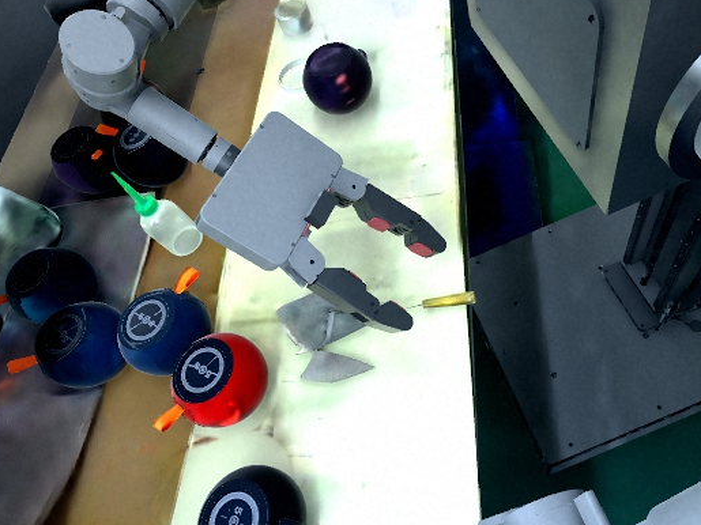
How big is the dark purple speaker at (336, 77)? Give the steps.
True size: about 13.3 cm
Opposite edges: (321, 46), (353, 111)
Size in pixels = sqrt((353 - 321)^2 + (111 - 46)^2) = 72 px
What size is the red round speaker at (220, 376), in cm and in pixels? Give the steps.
True size: about 12.9 cm
Opposite edges: (202, 426), (236, 334)
Size in pixels = sqrt((236 - 202)^2 + (426 - 334)^2) = 98 px
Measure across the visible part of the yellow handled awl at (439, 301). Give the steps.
True size: about 8.7 cm
Opposite edges: (418, 305), (474, 297)
Size in pixels = sqrt((474 - 418)^2 + (305 - 297)^2) = 57 px
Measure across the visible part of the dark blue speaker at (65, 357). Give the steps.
True size: about 11.7 cm
Opposite edges: (59, 310), (70, 387)
Size in pixels = sqrt((70 - 59)^2 + (387 - 310)^2) = 78 px
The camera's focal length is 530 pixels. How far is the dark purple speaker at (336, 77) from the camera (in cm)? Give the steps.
Distance from the camera = focal length * true size / size in pixels = 530 * 13.3 / 72 = 97.9 cm
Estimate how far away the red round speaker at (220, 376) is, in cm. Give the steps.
Distance from the camera = focal length * true size / size in pixels = 530 * 12.9 / 98 = 69.8 cm
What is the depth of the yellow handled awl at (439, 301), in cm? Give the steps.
Distance from the camera = focal length * true size / size in pixels = 530 * 8.7 / 57 = 80.9 cm
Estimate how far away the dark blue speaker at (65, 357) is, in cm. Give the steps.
Distance from the camera = focal length * true size / size in pixels = 530 * 11.7 / 78 = 79.5 cm
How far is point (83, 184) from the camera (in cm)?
99.1
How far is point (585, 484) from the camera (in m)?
1.41
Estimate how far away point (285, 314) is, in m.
0.82
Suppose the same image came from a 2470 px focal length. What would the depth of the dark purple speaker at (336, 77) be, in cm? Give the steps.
Distance from the camera = focal length * true size / size in pixels = 2470 * 13.3 / 72 = 456.3 cm
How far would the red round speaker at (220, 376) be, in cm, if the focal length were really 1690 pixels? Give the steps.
Distance from the camera = focal length * true size / size in pixels = 1690 * 12.9 / 98 = 222.5 cm
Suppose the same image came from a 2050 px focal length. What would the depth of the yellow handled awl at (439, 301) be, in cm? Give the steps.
Distance from the camera = focal length * true size / size in pixels = 2050 * 8.7 / 57 = 312.9 cm
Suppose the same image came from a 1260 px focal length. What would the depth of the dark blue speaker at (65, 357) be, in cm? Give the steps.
Distance from the camera = focal length * true size / size in pixels = 1260 * 11.7 / 78 = 189.0 cm
